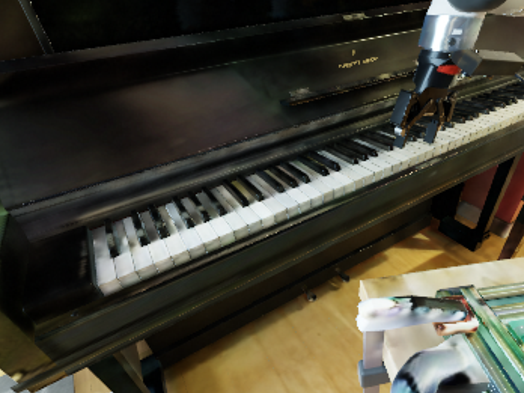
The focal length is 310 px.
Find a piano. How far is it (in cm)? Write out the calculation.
Pixel: (127, 94)
Endpoints: (182, 36), (199, 154)
Size in the image = √((199 − 182)² + (154 − 36)²) = 119 px
Physical size ≈ 19.6 cm
Depth = focal length × physical size / size in the image = 310 × 19.6 / 119 = 51.1 cm
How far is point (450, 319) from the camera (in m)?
0.272
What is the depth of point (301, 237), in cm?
50.7
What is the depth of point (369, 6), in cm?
71.6
